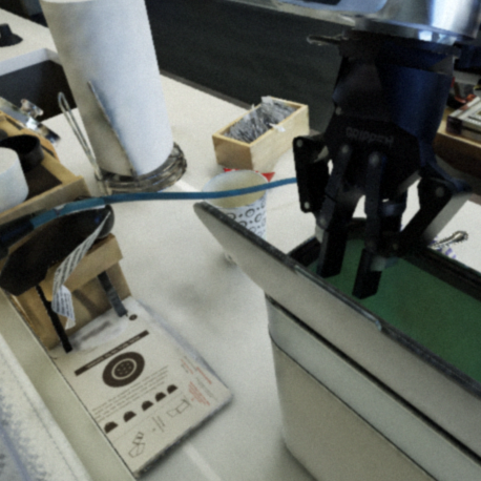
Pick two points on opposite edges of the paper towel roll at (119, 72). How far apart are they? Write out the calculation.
True span ≈ 13.8 cm
Opposite edges: (71, 89), (156, 59)
Apparent span = √((156 − 71)² + (89 − 59)²) = 90 px
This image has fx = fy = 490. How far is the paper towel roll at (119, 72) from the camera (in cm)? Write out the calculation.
Distance from the camera = focal length × true span / apparent span = 490 × 13.8 / 90 = 75.1 cm
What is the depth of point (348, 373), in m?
0.30
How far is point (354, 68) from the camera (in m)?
0.31
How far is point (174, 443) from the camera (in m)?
0.48
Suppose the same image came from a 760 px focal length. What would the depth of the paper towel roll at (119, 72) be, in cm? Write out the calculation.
Distance from the camera = focal length × true span / apparent span = 760 × 13.8 / 90 = 116.5 cm
